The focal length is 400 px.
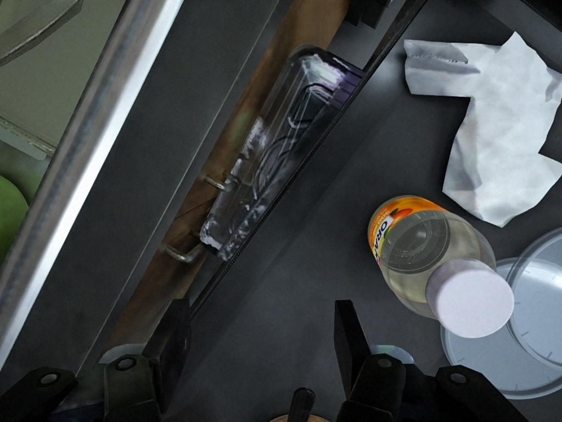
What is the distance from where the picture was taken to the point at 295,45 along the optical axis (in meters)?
0.56

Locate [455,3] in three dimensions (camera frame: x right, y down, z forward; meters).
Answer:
(0.125, -0.149, 0.284)

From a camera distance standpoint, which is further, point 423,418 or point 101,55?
point 101,55

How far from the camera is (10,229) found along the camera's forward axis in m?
0.39

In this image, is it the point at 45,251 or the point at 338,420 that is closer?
the point at 338,420

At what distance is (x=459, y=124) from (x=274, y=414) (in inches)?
11.45

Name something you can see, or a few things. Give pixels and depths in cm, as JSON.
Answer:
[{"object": "white crumpled napkin", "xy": [488, 150], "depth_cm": 27.8}, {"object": "dark spoon", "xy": [302, 404], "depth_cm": 28.9}, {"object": "knife", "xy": [50, 12], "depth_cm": 38.6}, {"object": "bottle", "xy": [426, 240], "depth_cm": 20.7}]

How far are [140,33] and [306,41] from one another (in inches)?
16.15

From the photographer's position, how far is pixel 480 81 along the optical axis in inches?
10.58

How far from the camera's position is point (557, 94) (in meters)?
0.28

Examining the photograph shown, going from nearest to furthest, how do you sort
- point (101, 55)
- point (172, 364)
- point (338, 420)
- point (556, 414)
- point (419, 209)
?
point (338, 420) < point (172, 364) < point (419, 209) < point (101, 55) < point (556, 414)

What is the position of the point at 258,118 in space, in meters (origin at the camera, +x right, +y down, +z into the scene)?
(-0.029, -0.123, 0.525)

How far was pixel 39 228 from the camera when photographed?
30.0 cm

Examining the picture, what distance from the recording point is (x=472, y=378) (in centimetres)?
10.5

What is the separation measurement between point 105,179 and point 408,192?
0.757ft

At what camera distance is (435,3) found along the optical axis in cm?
28.5

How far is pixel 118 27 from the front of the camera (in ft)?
0.89

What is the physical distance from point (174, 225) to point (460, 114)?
0.34 metres
